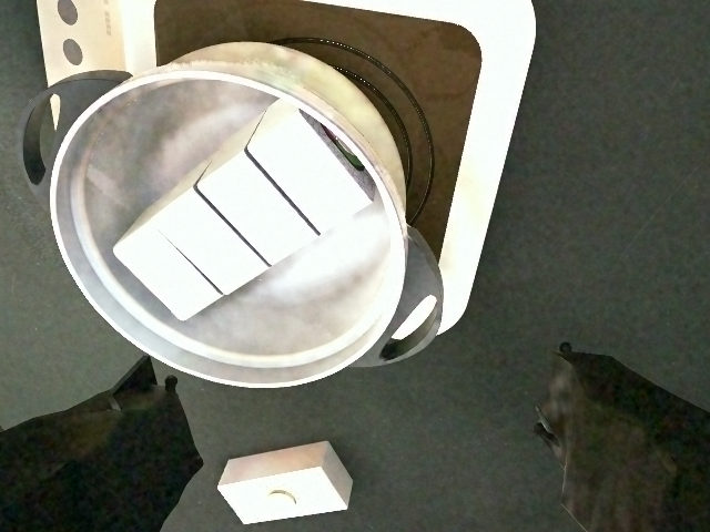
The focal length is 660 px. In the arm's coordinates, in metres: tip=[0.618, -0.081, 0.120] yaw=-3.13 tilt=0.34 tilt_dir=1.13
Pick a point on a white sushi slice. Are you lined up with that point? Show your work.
White sushi slice: pixel (229, 262)
Going straight down, the gripper lands at: (430, 84)
Offset right in the image: about -0.062 m
Offset up in the image: about -0.050 m
Image right, in the arm's axes = (cos(yaw), sin(yaw)) = (cos(-3.13), sin(-3.13)) = (-1.000, -0.012)
Image up, in the arm's axes = (-sin(yaw), cos(yaw)) = (0.012, -1.000)
Move = offset right * image right + offset up * image up = -0.062 * (-1.000, -0.012) + (-0.050) * (0.012, -1.000) = (0.061, 0.051) m
Target = tip + move = (0.618, -0.081) + (0.061, 0.051) = (0.679, -0.030) m
Length of the move = sqrt(0.061^2 + 0.051^2) = 0.080 m
Lined up (within 0.02 m)? 0.080 >= 0.02, so no
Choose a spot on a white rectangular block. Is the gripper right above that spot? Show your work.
White rectangular block: pixel (259, 489)
Going straight down, the gripper lands at: (430, 84)
Offset right in the image: about -0.083 m
Offset up in the image: about -0.246 m
Image right, in the arm's axes = (cos(yaw), sin(yaw)) = (cos(-3.13), sin(-3.13)) = (-1.000, -0.012)
Image up, in the arm's axes = (-sin(yaw), cos(yaw)) = (0.012, -1.000)
Move = offset right * image right + offset up * image up = -0.083 * (-1.000, -0.012) + (-0.246) * (0.012, -1.000) = (0.080, 0.247) m
Target = tip + move = (0.618, -0.081) + (0.080, 0.247) = (0.698, 0.166) m
Length of the move = sqrt(0.080^2 + 0.247^2) = 0.260 m
Lined up (within 0.02 m)? 0.260 >= 0.02, so no
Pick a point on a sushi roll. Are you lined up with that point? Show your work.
Sushi roll: pixel (133, 253)
Going straight down, the gripper lands at: (430, 84)
Offset right in the image: about -0.095 m
Offset up in the image: about -0.049 m
Image right, in the arm's axes = (cos(yaw), sin(yaw)) = (cos(-3.13), sin(-3.13)) = (-1.000, -0.012)
Image up, in the arm's axes = (-sin(yaw), cos(yaw)) = (0.012, -1.000)
Move = offset right * image right + offset up * image up = -0.095 * (-1.000, -0.012) + (-0.049) * (0.012, -1.000) = (0.094, 0.050) m
Target = tip + move = (0.618, -0.081) + (0.094, 0.050) = (0.712, -0.031) m
Length of the move = sqrt(0.094^2 + 0.050^2) = 0.106 m
Lined up (within 0.02 m)? 0.106 >= 0.02, so no
